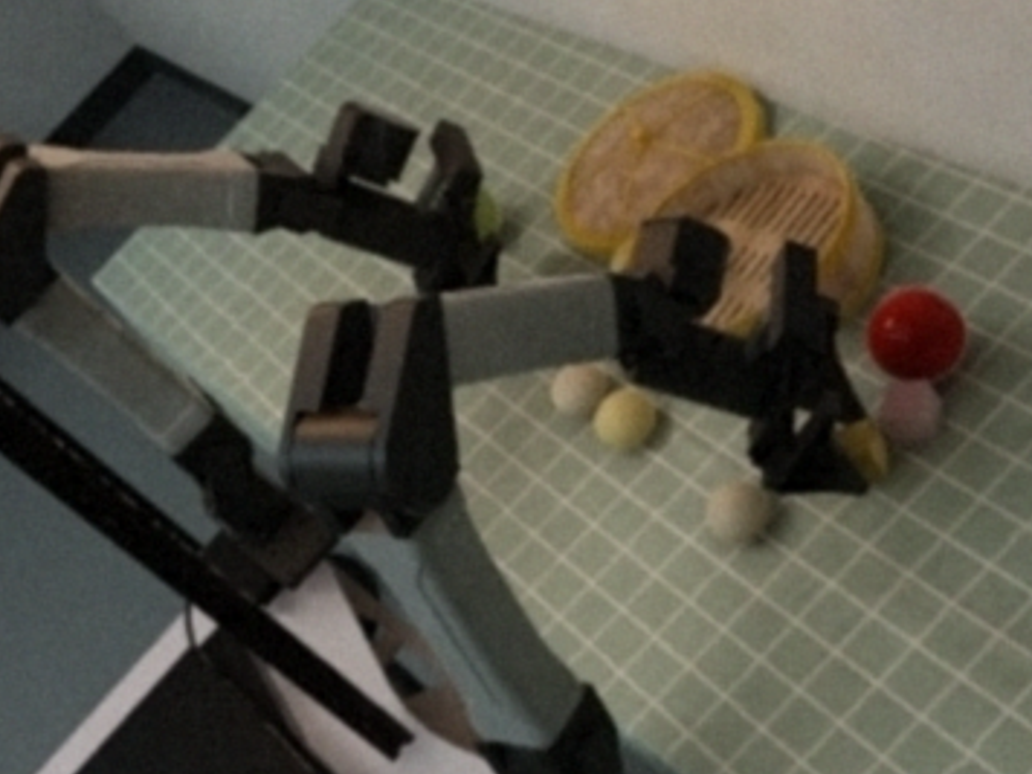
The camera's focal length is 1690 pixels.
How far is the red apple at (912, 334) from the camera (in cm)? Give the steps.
Real size: about 7.5 cm
Opposite edges: (867, 334), (967, 334)
Apparent size = 967 - 867 = 100 px
Distance = focal length * real size / apparent size = 1690 * 7.5 / 100 = 126.8 cm
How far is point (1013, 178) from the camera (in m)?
1.391
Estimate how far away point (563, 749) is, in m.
1.116
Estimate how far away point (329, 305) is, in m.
1.008
